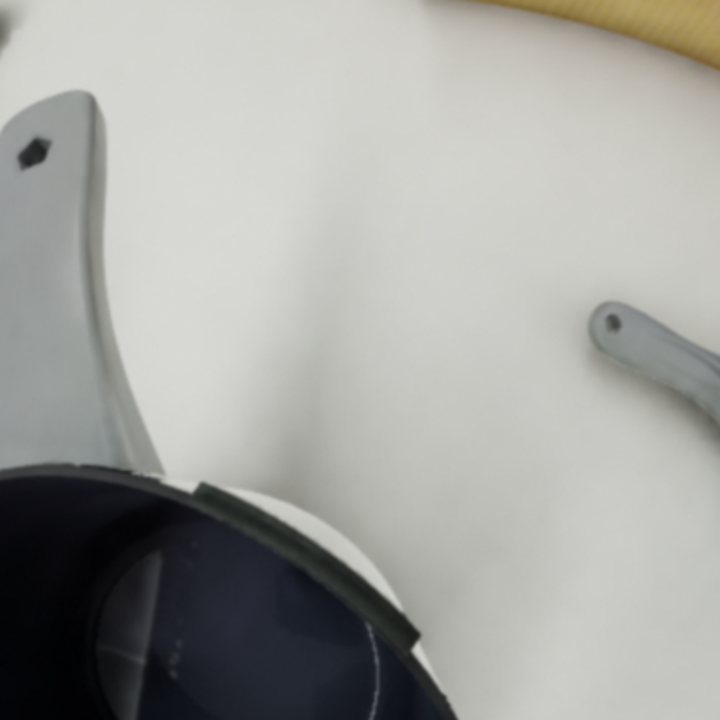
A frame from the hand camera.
Q: Report the point-to-point distance between the point at column 94, row 297 and the teal pan at column 642, row 340. Tell me briefly.
A: Best guess: 15.3 cm.
Q: Quick one: depth of the point at column 94, row 297? Tell me briefly.
A: 7.1 cm from the camera.
Q: camera to the teal pan at column 642, row 340 distance pls
Tell me briefly.
A: Maybe 15.0 cm.
